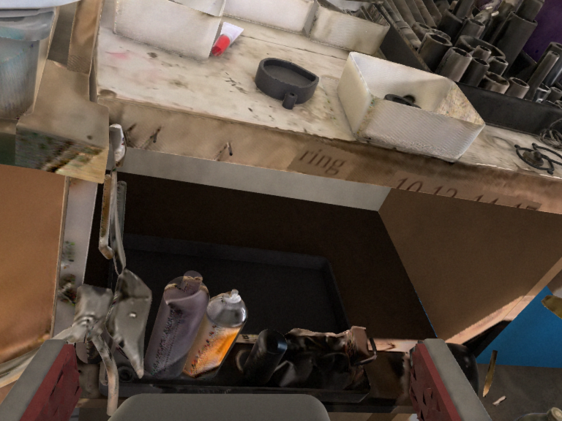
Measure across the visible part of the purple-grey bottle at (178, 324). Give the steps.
Actual size ≈ 5.3 cm
Edges: (156, 318), (198, 331)
Apparent size = √((198 − 156)² + (331 − 318)²) = 44 px
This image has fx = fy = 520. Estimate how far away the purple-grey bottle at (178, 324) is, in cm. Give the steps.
Depth = focal length × actual size / apparent size = 520 × 5.3 / 44 = 62.6 cm
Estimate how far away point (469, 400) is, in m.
0.114
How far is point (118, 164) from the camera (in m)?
0.398
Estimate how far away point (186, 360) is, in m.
0.686
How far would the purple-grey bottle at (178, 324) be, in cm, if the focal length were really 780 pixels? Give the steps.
Depth = focal length × actual size / apparent size = 780 × 5.3 / 44 = 94.0 cm
